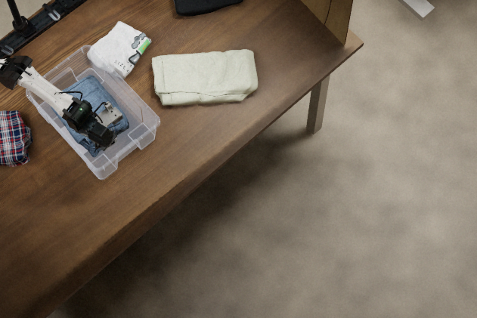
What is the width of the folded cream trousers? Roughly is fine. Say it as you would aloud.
eighteen centimetres

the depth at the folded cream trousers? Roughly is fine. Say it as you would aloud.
four hundred forty-eight centimetres

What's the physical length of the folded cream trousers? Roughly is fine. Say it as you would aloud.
thirty-five centimetres

